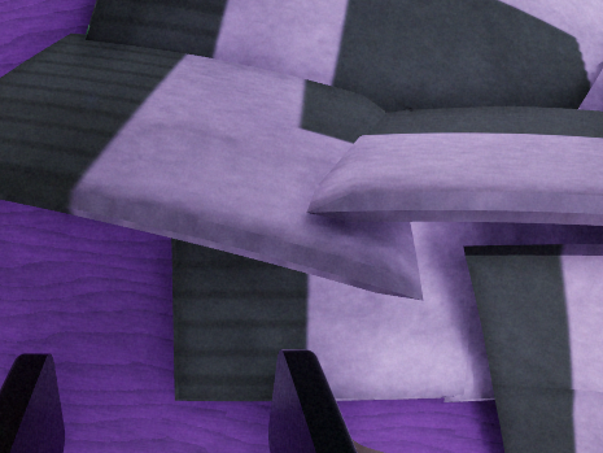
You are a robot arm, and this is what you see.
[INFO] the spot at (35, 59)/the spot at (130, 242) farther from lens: the spot at (130, 242)
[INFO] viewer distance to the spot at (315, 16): 4.6 in
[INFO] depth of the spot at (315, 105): 4.1 in
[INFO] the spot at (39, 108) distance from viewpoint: 3.0 in
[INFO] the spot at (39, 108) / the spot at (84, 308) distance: 2.3 in
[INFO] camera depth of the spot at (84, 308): 4.6 in
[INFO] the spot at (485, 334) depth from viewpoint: 4.4 in
